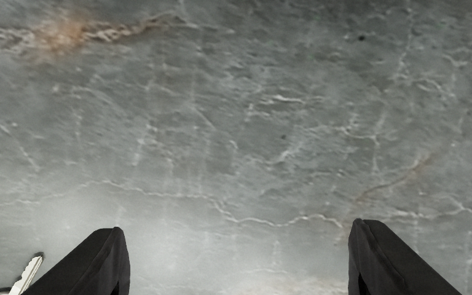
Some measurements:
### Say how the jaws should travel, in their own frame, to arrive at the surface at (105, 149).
The gripper should go 4.3 centimeters left, 1.1 centimeters down and 5.9 centimeters forward.

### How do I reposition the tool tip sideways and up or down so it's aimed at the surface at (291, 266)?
You'd go 2.0 centimeters right and 5.7 centimeters down.

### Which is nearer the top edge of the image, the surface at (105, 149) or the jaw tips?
The surface at (105, 149) is nearer the top of the image than the jaw tips.

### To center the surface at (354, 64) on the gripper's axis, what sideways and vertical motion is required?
You'd move 3.8 centimeters right and 1.6 centimeters up.

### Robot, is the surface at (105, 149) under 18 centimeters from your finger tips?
Yes.

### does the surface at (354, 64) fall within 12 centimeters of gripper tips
Yes.

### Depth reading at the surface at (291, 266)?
I'd estimate 17.4 centimeters.

